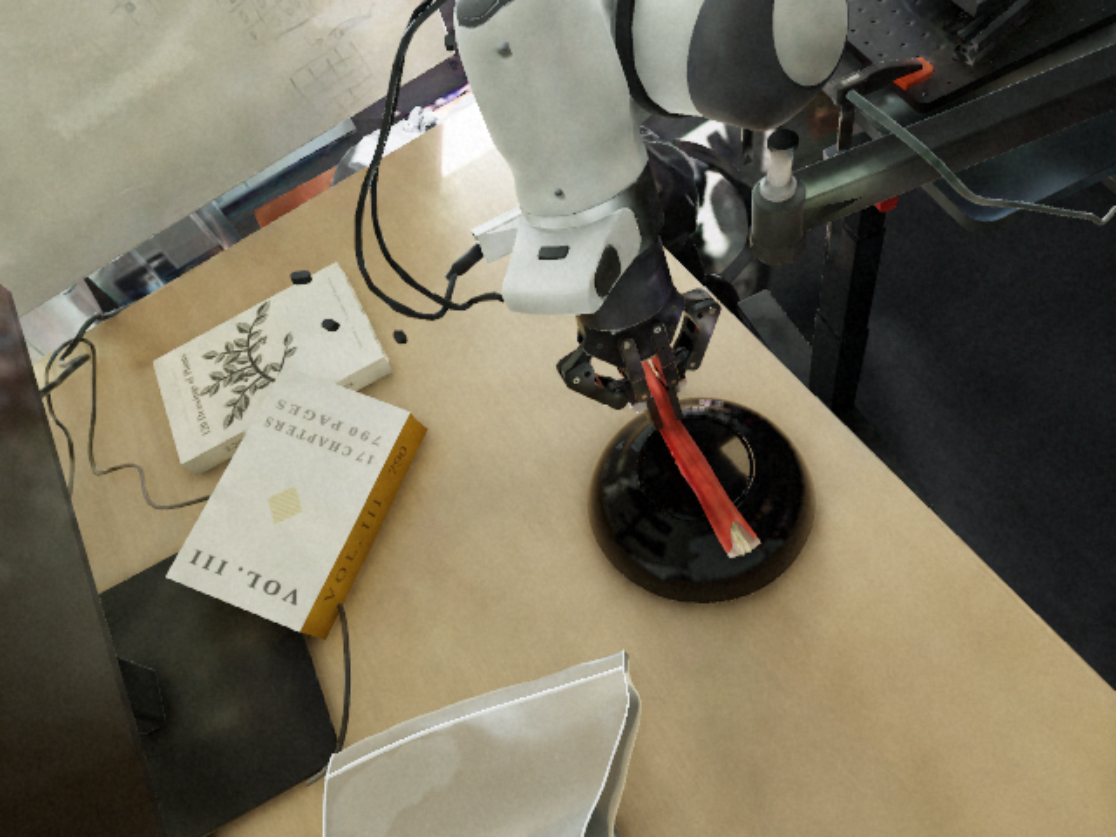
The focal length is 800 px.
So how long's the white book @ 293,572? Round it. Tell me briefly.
My estimate is 22cm.
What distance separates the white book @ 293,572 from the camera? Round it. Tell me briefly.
Around 71cm.
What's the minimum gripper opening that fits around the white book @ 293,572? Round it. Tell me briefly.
That'd be about 15cm.
